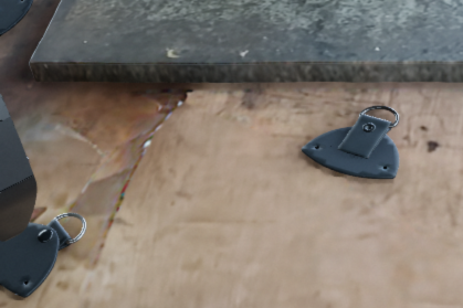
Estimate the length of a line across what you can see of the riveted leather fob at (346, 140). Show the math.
True size: about 4.3 cm
Edges: (310, 140), (394, 142)
Size in the image = sqrt((394 - 310)^2 + (142 - 140)^2) = 84 px
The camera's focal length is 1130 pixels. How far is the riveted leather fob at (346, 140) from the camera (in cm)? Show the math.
Depth = focal length * true size / size in the image = 1130 * 4.3 / 84 = 57.8 cm
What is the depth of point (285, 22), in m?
0.641
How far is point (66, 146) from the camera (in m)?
0.609
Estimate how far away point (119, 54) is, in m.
0.639
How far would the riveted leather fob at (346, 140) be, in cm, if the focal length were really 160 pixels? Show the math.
Depth = focal length * true size / size in the image = 160 * 4.3 / 84 = 8.2 cm
